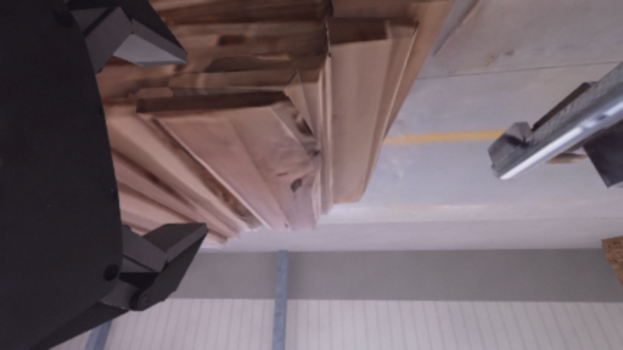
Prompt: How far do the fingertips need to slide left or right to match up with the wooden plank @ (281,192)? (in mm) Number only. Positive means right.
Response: 8

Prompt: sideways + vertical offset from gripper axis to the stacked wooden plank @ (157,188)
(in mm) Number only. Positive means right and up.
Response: (-180, -73)

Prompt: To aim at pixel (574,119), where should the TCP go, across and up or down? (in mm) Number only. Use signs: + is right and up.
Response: (335, 24)

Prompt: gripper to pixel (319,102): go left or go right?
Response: right

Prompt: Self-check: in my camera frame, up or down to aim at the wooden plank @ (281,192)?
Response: down

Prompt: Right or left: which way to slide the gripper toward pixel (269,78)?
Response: right

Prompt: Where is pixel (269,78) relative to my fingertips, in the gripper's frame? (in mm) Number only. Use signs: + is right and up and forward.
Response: (32, 65, 88)

